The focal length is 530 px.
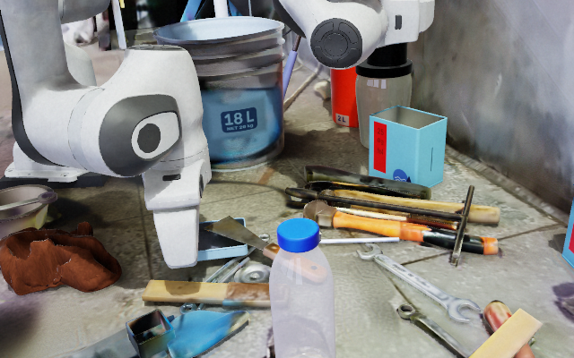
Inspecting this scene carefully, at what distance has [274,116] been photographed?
3.524ft

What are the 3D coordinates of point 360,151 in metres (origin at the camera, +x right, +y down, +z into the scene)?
(0.154, -0.058, 1.112)

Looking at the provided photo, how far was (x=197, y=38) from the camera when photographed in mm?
1166

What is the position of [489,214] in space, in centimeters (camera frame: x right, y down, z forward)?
(30.7, 5.4, 80.0)

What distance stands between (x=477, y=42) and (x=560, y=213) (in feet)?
1.091

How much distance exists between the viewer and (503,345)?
549 mm

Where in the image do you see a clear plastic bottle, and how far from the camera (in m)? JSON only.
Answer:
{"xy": [294, 322], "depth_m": 0.500}

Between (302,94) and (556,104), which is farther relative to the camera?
(302,94)

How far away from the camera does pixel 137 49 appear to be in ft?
1.936

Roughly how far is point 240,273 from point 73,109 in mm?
316

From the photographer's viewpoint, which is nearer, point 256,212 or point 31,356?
point 31,356

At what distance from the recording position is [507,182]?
930 millimetres

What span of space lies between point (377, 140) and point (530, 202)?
27.4 cm

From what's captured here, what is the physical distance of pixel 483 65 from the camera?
941 millimetres

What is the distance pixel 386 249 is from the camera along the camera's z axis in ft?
2.549

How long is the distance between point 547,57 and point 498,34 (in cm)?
11.5

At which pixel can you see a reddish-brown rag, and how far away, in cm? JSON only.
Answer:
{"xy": [48, 268], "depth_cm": 73.5}

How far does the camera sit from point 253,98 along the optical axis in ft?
3.336

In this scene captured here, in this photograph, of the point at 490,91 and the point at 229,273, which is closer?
the point at 229,273

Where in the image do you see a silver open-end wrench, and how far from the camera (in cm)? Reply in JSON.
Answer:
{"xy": [440, 297], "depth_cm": 65.8}
